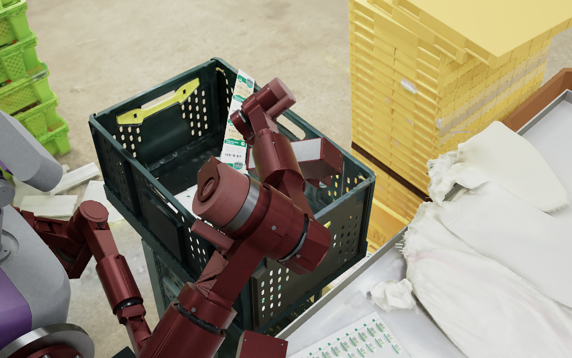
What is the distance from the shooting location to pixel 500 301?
1.33 meters

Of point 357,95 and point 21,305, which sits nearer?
point 21,305

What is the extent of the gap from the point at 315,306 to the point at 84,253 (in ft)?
1.59

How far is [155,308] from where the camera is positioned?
2.28m

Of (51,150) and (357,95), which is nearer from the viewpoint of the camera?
(357,95)

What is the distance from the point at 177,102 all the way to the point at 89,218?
523 mm

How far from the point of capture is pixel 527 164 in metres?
1.54

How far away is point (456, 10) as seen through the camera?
183.1cm

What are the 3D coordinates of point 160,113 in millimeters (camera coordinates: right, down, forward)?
(-332, -173, 1724)

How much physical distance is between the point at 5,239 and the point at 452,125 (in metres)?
1.48

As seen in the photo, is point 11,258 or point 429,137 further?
point 429,137

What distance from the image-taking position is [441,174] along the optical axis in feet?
4.96

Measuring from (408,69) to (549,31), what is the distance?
0.41 m

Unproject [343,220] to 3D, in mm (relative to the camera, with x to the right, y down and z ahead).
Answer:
(127, 92, 1447)

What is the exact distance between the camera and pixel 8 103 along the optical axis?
98.20 inches

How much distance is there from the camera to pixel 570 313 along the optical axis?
1.31m

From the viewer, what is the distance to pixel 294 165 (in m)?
0.88
